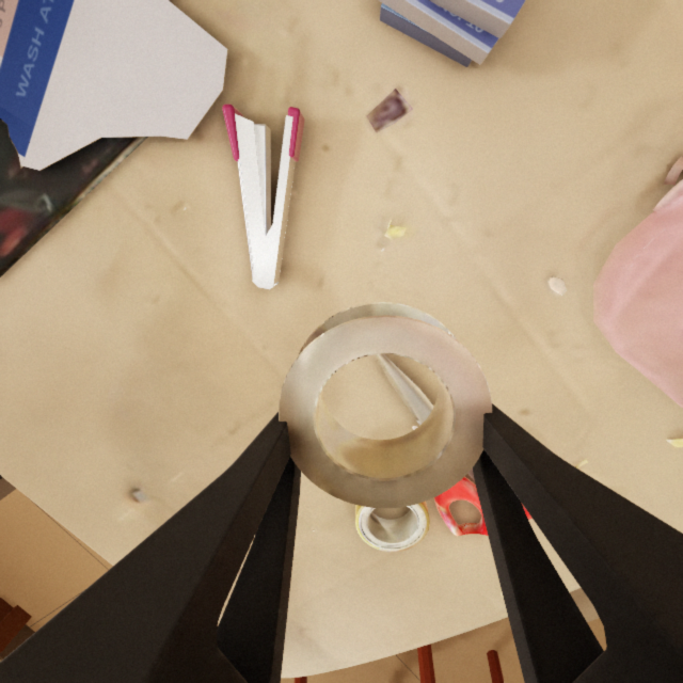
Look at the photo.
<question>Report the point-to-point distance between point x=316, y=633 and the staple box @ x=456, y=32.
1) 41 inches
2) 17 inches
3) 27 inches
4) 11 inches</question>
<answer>2</answer>
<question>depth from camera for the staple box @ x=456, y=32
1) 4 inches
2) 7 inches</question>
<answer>2</answer>
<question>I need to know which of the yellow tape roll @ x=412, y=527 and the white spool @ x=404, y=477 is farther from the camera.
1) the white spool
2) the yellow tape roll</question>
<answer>2</answer>
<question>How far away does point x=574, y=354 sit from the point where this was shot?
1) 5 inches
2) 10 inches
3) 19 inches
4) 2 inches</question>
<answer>2</answer>
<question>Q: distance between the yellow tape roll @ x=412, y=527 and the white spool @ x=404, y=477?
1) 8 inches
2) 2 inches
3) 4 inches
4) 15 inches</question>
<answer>1</answer>
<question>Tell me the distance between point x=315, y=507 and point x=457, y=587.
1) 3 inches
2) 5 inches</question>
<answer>2</answer>
